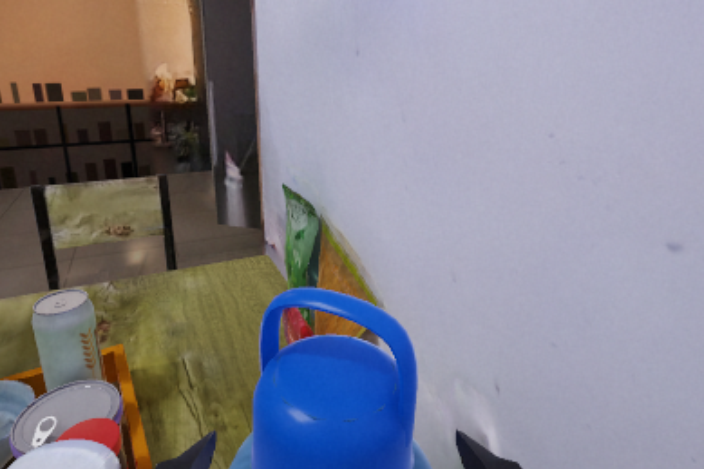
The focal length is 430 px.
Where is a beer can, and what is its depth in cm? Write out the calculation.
Position in the image: (60, 361)
Endpoints: (58, 291), (74, 381)
Size in the image = √((74 - 58)² + (381 - 291)²) = 91 px
Physical size ≈ 10.7 cm
Depth = focal length × physical size / size in the image = 430 × 10.7 / 91 = 50.6 cm
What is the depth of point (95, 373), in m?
0.529
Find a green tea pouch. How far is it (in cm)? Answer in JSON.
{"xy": [304, 216], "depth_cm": 68.5}
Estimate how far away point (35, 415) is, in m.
0.455
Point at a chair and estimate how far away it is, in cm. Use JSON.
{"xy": [96, 221], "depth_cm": 122.7}
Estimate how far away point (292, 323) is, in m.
0.624
